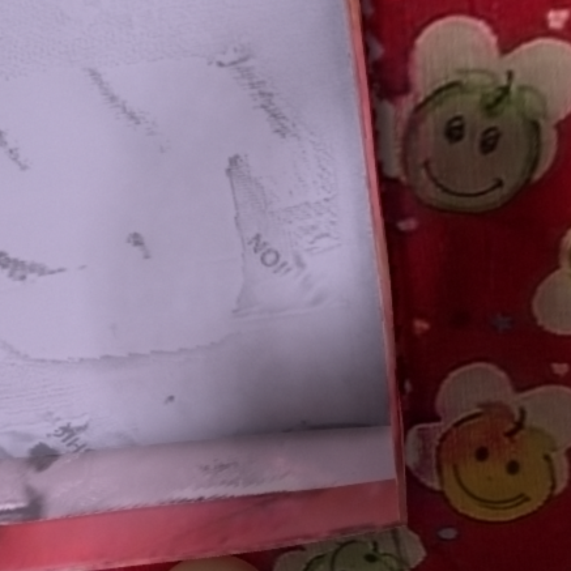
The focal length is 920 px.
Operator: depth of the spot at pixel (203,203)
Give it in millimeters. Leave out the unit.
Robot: 189
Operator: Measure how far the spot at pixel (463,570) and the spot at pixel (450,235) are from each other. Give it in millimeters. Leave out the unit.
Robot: 85
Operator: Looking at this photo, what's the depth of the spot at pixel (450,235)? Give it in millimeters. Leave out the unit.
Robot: 191
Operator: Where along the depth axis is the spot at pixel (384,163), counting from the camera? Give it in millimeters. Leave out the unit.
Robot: 184
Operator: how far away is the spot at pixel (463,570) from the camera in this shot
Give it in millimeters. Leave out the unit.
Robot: 220
